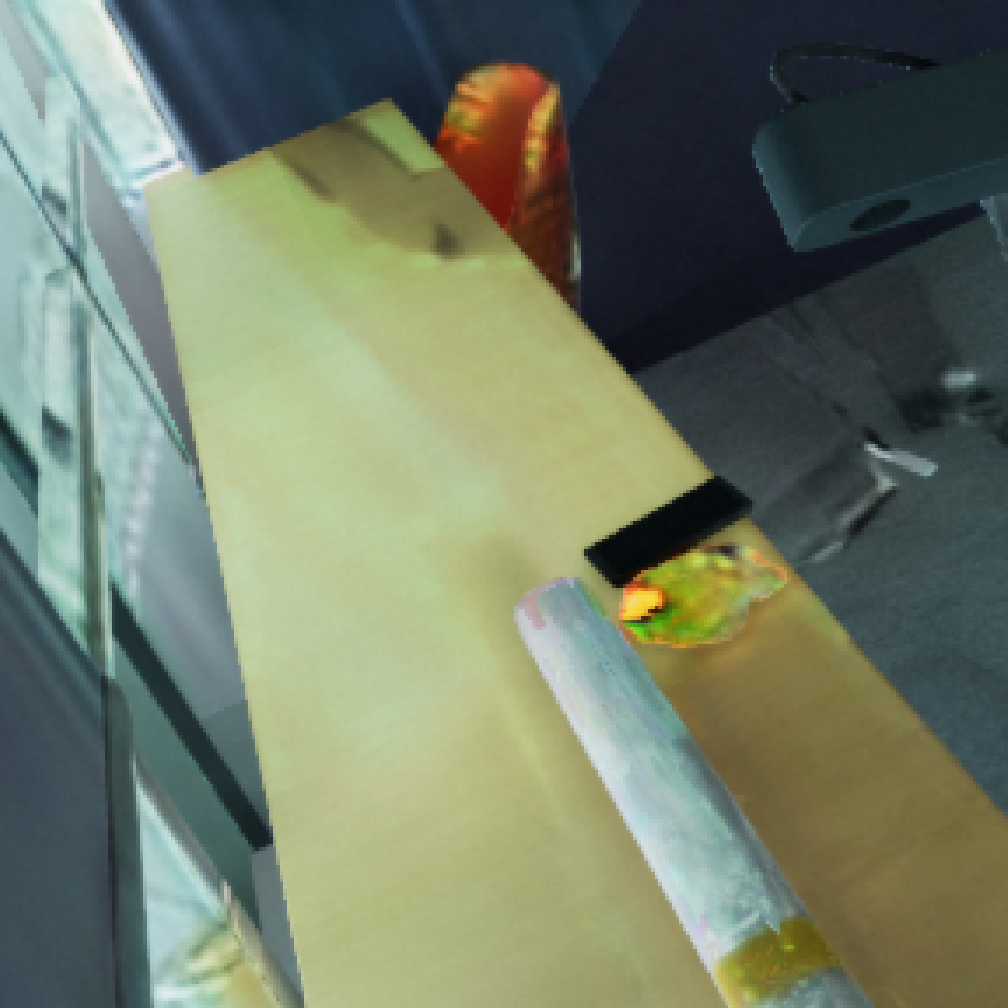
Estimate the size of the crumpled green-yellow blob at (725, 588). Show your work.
True span ≈ 13.1 cm
Opposite edges: (630, 626), (779, 567)
Apparent span = √((779 - 630)² + (626 - 567)²) = 160 px
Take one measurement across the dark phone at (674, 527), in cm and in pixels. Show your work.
True span ≈ 14.6 cm
Opposite edges: (598, 570), (741, 490)
Apparent span = √((741 - 598)² + (570 - 490)²) = 164 px
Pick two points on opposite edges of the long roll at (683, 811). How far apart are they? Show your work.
True span ≈ 6.7 cm
Opposite edges: (637, 843), (724, 784)
Apparent span = √((724 - 637)² + (843 - 784)²) = 105 px
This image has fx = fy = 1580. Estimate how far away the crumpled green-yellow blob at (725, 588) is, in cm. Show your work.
Distance from the camera = focal length × true span / apparent span = 1580 × 13.1 / 160 = 129.4 cm
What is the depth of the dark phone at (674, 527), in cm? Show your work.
Distance from the camera = focal length × true span / apparent span = 1580 × 14.6 / 164 = 140.7 cm
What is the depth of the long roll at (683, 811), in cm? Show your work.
Distance from the camera = focal length × true span / apparent span = 1580 × 6.7 / 105 = 100.8 cm
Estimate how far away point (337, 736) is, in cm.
129.8
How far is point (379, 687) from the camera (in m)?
1.338
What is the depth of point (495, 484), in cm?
156.7
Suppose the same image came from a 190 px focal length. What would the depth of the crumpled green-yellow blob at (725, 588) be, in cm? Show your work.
Distance from the camera = focal length × true span / apparent span = 190 × 13.1 / 160 = 15.6 cm
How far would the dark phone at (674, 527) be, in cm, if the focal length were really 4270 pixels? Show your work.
Distance from the camera = focal length × true span / apparent span = 4270 × 14.6 / 164 = 380.1 cm
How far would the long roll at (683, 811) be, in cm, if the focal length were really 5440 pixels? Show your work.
Distance from the camera = focal length × true span / apparent span = 5440 × 6.7 / 105 = 347.1 cm
